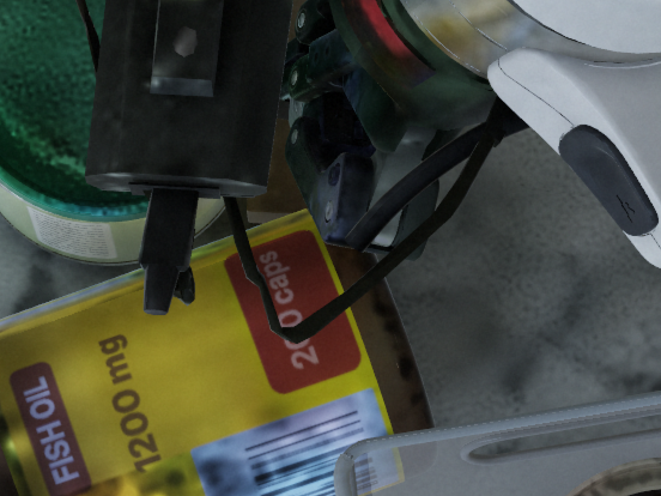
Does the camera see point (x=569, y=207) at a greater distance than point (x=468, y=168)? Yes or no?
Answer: yes
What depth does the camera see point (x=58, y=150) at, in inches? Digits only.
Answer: 42.9
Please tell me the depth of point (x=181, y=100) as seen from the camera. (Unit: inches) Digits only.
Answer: 35.8
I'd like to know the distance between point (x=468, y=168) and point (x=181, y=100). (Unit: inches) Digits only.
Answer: 3.1
